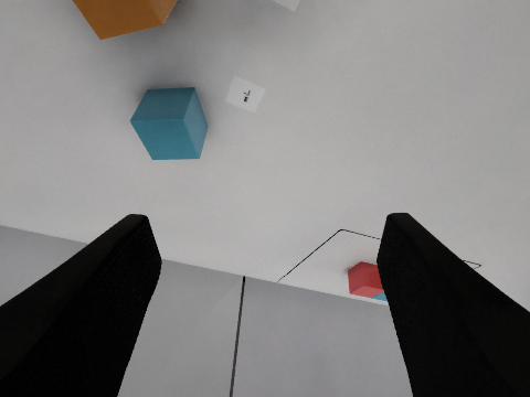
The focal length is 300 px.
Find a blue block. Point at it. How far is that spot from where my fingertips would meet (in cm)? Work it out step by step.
Where the fingertips would meet: pixel (268, 240), depth ~ 9.7 cm
Blue block: pixel (165, 135), depth ~ 22.7 cm
Forward = object depth - fingertip depth = 22.7 - 9.7 = 13.0 cm
Right of the fingertips ~ -8.3 cm
Down from the fingertips ~ -6.1 cm
Distance = sqrt(forward**2 + right**2 + down**2) = sqrt(13.0**2 + (-8.3)**2 + (-6.1)**2) = 16.6 cm
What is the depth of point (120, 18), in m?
0.162
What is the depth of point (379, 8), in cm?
18.8
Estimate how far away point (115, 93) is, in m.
0.247
